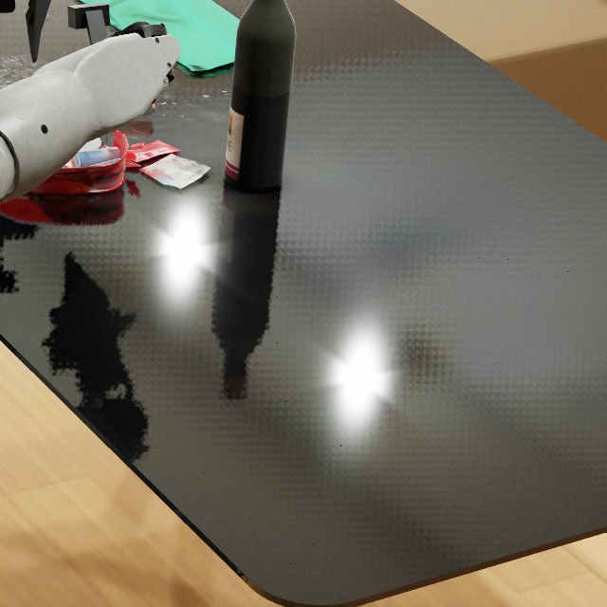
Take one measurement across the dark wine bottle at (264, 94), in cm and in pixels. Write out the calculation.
True size ≈ 6.8 cm
Edges: (231, 92), (290, 97)
Size in the image = √((290 - 231)² + (97 - 92)²) = 59 px
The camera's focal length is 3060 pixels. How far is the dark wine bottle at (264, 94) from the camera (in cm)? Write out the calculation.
Depth = focal length · true size / size in the image = 3060 · 6.8 / 59 = 352.7 cm
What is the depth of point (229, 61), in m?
3.908
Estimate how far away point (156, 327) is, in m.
3.307
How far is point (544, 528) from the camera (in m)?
3.003
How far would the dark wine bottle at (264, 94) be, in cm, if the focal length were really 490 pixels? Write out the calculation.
Depth = focal length · true size / size in the image = 490 · 6.8 / 59 = 56.5 cm
